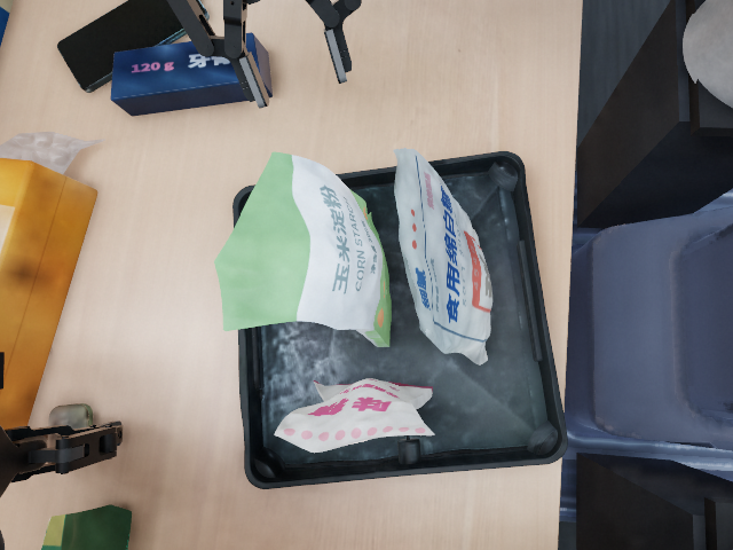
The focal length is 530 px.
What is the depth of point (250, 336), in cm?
49.5
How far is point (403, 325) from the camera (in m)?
0.503
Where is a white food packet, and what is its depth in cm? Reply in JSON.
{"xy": [464, 329], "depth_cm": 42.4}
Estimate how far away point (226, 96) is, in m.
0.554
